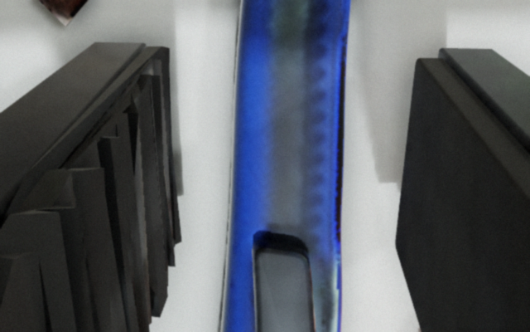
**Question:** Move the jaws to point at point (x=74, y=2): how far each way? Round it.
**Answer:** 0.03 meters left; 0.02 meters up.

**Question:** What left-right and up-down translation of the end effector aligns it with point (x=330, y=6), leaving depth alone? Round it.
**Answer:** 0.01 meters right; 0.02 meters up.

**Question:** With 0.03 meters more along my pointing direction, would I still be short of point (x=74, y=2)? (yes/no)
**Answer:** No.

